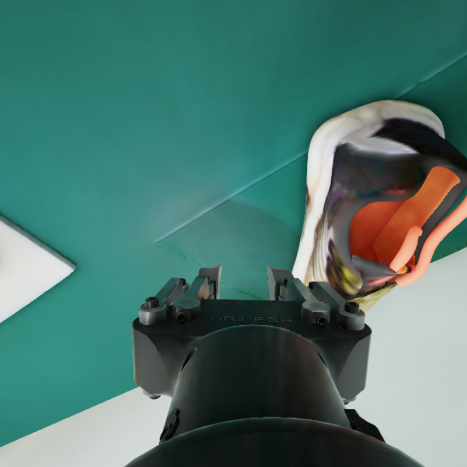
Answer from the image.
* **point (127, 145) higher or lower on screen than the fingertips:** higher
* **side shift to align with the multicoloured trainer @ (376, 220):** 13.7 centimeters right
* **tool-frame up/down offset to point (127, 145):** 9.7 centimeters up
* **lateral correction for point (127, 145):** 10.2 centimeters left
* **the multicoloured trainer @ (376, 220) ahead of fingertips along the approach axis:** 8.3 centimeters
